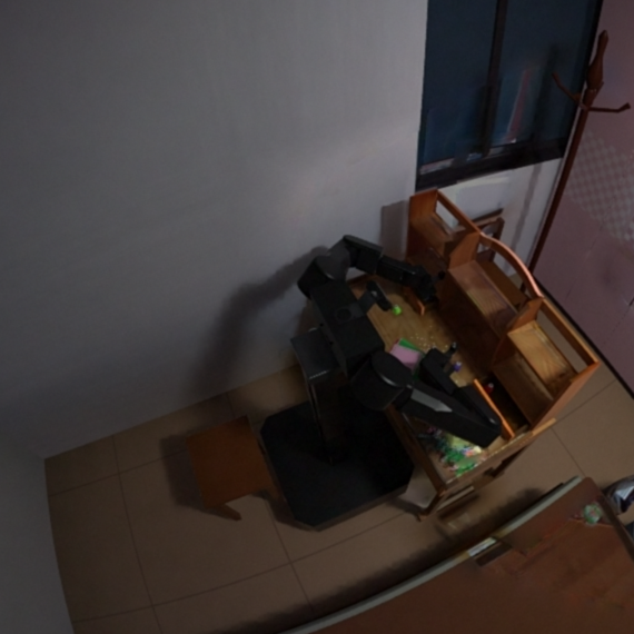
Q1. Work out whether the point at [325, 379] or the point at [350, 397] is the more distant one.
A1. the point at [350, 397]

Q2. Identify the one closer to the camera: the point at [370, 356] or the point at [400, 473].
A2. the point at [370, 356]

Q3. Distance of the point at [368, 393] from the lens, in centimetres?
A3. about 100.5 centimetres

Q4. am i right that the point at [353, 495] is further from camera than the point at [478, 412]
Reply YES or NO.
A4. YES

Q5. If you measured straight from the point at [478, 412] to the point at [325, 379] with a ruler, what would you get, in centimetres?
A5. about 45.3 centimetres

